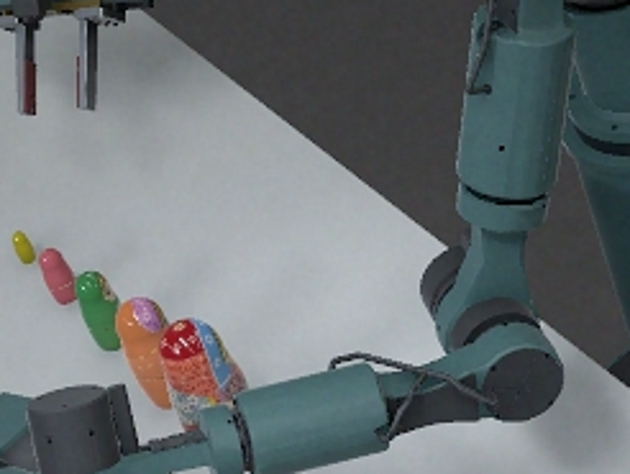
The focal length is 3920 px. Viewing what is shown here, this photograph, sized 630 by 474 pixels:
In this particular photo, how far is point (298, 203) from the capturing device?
2.998 m

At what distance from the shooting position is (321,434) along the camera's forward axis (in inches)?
98.16

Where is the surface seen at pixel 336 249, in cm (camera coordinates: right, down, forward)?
(1.6, 1.0, 293.9)

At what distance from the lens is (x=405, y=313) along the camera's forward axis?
9.370 feet

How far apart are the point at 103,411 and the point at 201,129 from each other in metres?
0.671

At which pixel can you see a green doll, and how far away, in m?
(93, 308), 2.903 m

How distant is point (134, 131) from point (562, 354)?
51.8 cm

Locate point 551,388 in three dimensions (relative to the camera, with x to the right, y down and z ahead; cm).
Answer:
(15.3, 9.8, 253.7)

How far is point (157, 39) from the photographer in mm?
3228

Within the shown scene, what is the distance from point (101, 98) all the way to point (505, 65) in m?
0.779

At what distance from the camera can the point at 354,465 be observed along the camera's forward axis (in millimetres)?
2747

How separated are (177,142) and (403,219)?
250 mm

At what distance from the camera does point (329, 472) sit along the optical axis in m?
2.750

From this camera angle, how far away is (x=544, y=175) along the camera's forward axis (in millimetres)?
2512

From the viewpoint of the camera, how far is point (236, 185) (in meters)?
3.040
